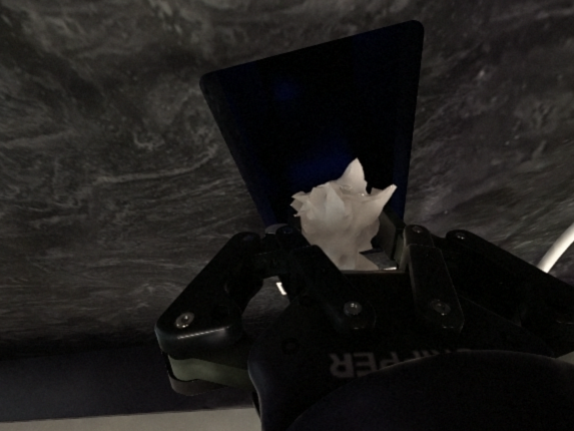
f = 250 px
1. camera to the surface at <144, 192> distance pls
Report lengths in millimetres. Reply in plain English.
218 millimetres.
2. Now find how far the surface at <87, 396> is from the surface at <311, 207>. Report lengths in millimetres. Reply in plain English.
It's about 575 millimetres.
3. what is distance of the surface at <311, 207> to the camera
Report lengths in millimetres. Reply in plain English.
I'd say 139 millimetres.
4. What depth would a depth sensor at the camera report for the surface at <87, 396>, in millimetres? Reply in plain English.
Somewhere near 462 millimetres.
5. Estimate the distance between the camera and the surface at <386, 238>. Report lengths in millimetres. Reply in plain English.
Around 142 millimetres.
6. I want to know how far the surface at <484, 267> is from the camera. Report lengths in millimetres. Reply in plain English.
Close to 108 millimetres.
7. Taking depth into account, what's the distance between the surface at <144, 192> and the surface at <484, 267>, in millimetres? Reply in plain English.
I'd say 239 millimetres.
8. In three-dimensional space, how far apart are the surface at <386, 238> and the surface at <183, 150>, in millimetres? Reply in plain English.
Roughly 153 millimetres.
